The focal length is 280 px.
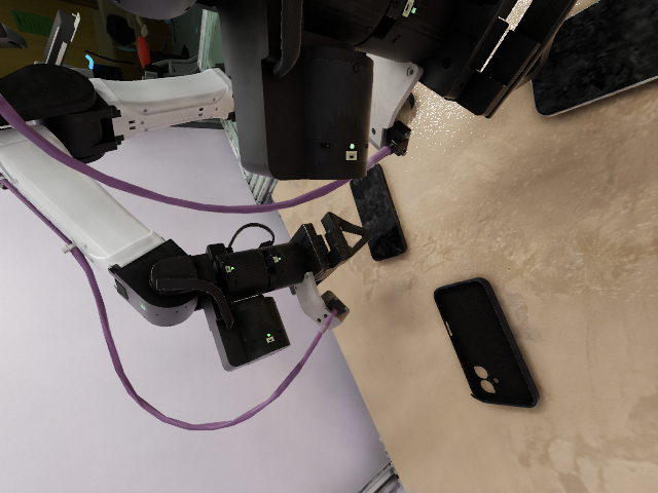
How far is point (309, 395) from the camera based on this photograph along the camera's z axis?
62.2 centimetres

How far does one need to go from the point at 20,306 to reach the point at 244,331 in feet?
1.596

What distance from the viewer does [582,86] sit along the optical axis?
234 mm

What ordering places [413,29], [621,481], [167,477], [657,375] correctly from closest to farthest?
[413,29] < [657,375] < [621,481] < [167,477]

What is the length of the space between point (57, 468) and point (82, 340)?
0.185m

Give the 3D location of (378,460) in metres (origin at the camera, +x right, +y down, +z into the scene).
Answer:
(0.109, 0.469, 0.617)

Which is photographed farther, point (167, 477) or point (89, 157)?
point (167, 477)

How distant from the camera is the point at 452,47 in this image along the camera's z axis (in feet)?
0.565

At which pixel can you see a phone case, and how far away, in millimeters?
(500,353), 337 millimeters

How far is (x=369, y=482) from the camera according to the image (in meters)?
0.578

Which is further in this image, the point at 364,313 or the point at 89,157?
the point at 364,313

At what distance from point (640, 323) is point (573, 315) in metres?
0.044

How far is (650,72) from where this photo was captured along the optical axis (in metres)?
0.205

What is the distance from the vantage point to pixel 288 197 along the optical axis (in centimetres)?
67.4

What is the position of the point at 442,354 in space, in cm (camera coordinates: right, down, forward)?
(16.4, 15.7, 40.8)

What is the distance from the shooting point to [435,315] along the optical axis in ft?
1.328

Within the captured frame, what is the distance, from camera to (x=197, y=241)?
0.687 m

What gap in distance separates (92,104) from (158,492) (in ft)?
1.860
